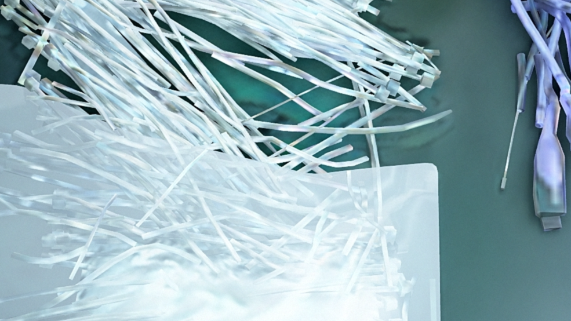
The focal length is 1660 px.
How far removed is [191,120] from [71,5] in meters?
0.06

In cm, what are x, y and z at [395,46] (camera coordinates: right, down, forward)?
(4.0, -4.2, 61.1)

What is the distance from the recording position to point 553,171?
1.951 feet

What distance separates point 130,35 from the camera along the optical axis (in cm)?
60.1

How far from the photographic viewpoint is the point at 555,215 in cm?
59.1

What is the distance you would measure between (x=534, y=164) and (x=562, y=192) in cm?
1.5

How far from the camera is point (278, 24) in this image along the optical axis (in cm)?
61.5

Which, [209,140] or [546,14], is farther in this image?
[546,14]

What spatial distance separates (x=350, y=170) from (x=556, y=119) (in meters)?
0.08

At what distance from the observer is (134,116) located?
58.9cm

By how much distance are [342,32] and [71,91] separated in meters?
0.10

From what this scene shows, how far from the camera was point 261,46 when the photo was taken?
60.6cm

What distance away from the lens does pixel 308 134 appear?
1.950 ft

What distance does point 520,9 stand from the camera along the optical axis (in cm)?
62.2

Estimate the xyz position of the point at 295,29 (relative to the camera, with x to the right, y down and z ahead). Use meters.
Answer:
(0.004, -0.048, 0.603)

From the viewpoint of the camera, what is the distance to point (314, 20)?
2.013 ft

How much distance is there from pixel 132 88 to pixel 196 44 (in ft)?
0.09

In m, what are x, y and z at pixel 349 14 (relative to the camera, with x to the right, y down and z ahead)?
(0.024, -0.055, 0.617)

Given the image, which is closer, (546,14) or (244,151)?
(244,151)
